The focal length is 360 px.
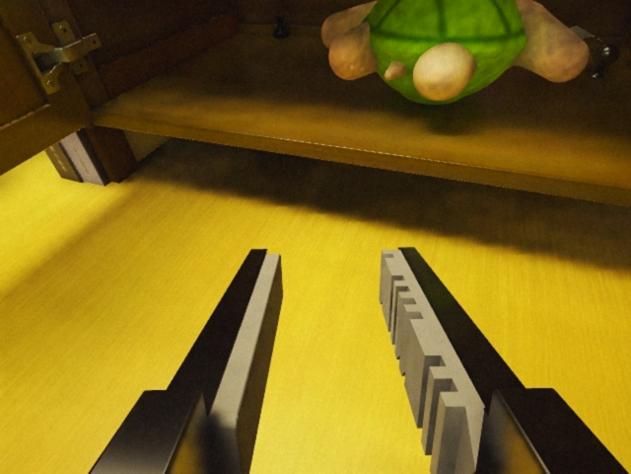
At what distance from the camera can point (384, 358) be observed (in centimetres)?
26.2

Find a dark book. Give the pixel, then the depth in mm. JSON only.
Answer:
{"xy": [59, 151], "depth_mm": 428}

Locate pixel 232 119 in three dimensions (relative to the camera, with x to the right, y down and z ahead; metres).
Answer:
(-0.082, -0.115, 0.355)

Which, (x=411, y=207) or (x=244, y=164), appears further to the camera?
(x=244, y=164)

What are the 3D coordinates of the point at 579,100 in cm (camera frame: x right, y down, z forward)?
(25.8, -13.3, 35.3)

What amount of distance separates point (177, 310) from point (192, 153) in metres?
0.268

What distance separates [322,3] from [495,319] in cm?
50.7

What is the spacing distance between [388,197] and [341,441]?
0.836 feet

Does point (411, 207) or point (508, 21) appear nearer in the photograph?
point (508, 21)

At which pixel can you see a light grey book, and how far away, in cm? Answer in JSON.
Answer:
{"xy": [86, 159], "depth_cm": 42.3}

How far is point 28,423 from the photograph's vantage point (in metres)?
0.241

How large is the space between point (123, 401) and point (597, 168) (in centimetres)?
37.7

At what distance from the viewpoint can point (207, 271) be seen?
0.334 meters

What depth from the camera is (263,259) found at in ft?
0.241

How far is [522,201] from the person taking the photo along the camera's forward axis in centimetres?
38.5

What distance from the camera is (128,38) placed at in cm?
42.1

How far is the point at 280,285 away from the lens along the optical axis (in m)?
0.076

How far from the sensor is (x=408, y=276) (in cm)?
6.5

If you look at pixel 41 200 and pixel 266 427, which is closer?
pixel 266 427
